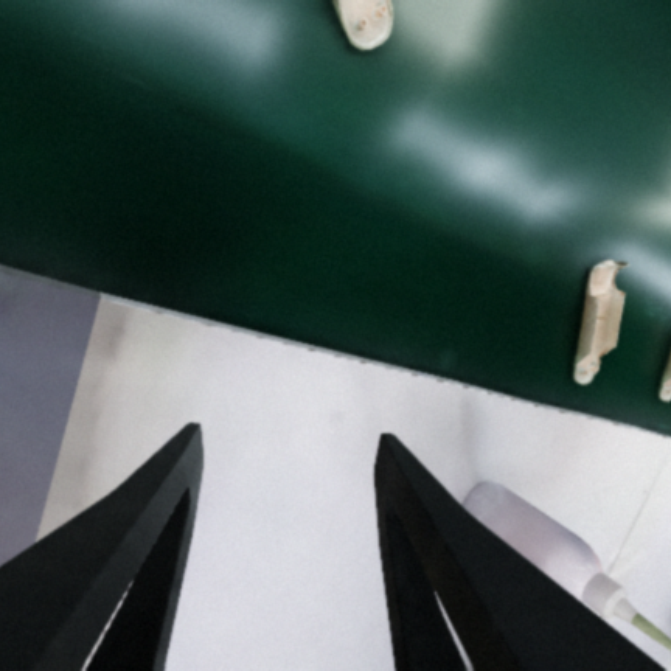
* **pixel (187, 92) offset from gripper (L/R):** 47 mm left.
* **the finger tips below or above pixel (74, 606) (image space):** Above.
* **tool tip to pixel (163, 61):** 160 mm.
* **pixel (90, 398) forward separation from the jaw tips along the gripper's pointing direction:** 62 mm.
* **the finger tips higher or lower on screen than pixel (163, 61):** Lower.
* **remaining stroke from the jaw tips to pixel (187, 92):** 128 mm.
